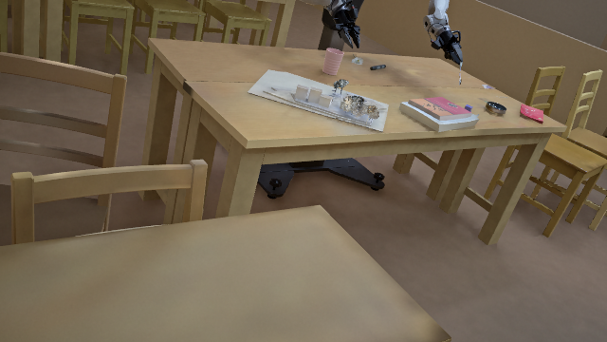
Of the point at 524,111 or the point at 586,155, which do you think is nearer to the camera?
the point at 524,111

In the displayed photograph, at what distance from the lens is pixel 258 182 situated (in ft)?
9.464

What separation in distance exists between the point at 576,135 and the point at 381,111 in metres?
2.016

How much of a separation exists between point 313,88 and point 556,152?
186.3cm

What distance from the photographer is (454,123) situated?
2.176m

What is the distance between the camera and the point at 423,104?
222.6 cm

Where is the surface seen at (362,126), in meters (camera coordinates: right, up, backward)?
(0.213, 0.159, -1.966)

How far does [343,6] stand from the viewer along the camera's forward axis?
7.599ft

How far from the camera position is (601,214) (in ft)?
11.254

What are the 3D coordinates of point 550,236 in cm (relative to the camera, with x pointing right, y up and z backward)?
(147.4, -38.8, -326.2)

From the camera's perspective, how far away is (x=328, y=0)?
2.324m

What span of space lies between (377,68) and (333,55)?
0.398m

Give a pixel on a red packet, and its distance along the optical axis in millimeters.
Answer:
(535,117), 2641 millimeters

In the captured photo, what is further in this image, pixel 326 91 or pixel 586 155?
pixel 586 155

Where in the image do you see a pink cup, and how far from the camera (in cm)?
[337,57], 238.8 cm

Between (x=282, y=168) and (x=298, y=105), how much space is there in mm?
1102

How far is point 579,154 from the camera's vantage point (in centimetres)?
326.7

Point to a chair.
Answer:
[568,160]

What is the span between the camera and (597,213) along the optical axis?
344.4 centimetres

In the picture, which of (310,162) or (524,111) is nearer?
(524,111)
